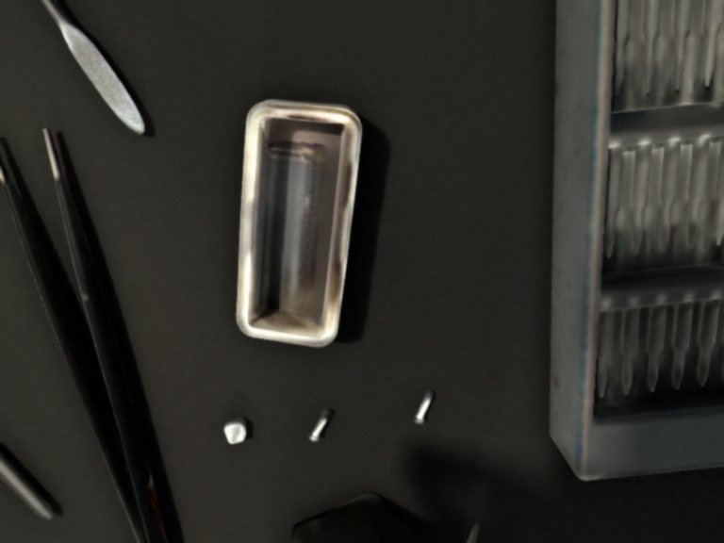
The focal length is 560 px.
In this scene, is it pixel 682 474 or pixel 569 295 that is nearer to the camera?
pixel 569 295

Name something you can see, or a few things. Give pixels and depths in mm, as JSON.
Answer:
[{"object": "metal spudger", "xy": [113, 92], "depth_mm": 141}, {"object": "black tweezers", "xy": [143, 525], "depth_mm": 172}]

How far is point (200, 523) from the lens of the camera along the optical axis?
0.184 meters

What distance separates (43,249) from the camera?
0.156 m

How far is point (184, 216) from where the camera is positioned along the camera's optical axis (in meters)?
0.155

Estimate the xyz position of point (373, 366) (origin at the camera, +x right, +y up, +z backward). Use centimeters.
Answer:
(0.4, -2.9, -16.9)

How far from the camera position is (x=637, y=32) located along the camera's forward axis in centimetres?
12.5

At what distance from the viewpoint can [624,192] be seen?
13.6 centimetres

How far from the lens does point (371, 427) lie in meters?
0.175

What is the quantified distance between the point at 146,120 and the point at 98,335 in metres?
0.061

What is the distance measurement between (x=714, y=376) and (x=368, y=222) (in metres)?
0.104

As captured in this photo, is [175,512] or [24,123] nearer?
[24,123]

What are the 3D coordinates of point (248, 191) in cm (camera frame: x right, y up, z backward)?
(-2.8, 2.0, -13.8)

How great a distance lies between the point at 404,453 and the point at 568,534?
0.065 m

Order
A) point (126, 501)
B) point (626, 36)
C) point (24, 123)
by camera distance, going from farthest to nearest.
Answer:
point (126, 501) > point (24, 123) > point (626, 36)

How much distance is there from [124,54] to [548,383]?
0.496 feet

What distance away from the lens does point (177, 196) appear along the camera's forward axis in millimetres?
153

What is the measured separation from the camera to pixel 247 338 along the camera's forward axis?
16.6 cm
